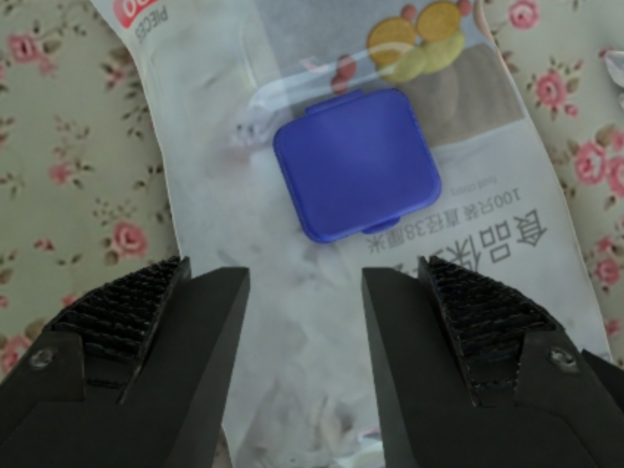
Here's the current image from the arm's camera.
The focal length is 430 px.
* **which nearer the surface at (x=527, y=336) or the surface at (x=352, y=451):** surface at (x=527, y=336)
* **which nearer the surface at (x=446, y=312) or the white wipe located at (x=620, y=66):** surface at (x=446, y=312)
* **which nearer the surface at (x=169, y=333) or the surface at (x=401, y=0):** surface at (x=169, y=333)
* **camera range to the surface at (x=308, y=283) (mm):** 217
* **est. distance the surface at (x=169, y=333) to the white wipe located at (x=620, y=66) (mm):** 264
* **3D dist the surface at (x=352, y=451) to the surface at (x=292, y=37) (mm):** 203
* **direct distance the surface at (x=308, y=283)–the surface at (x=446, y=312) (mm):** 121
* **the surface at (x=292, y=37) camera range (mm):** 194
